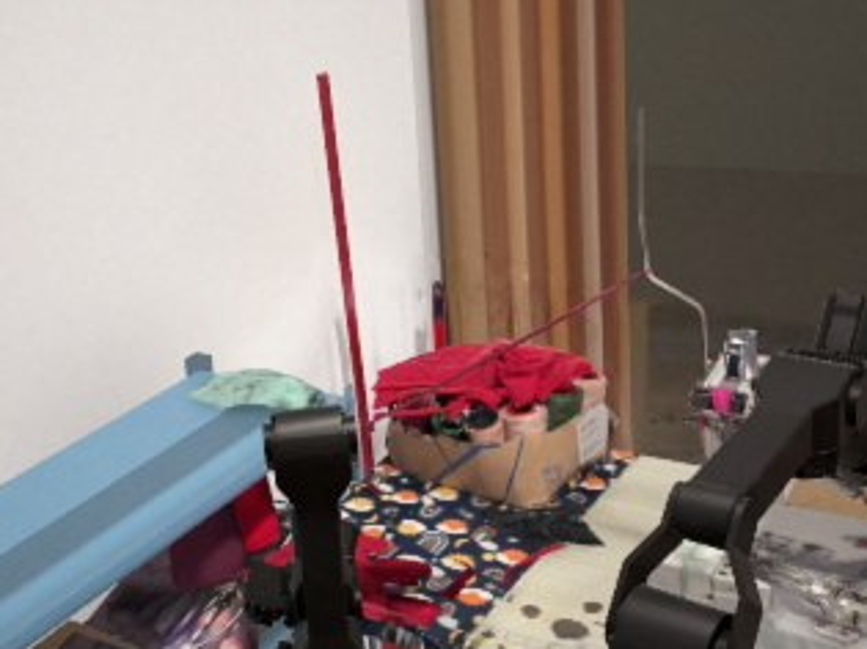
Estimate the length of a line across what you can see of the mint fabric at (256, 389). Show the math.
Physical size ≈ 19.1 cm
Endpoints: (196, 389), (318, 389)
Apparent size = 318 - 196 = 122 px
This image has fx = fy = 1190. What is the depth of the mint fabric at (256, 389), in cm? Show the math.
Depth = focal length · physical size / apparent size = 1190 · 19.1 / 122 = 186.3 cm
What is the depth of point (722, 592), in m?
1.290
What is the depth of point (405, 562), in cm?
153.5
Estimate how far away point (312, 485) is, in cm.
105.4
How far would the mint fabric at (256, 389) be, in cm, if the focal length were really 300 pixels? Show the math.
Depth = focal length · physical size / apparent size = 300 · 19.1 / 122 = 47.0 cm
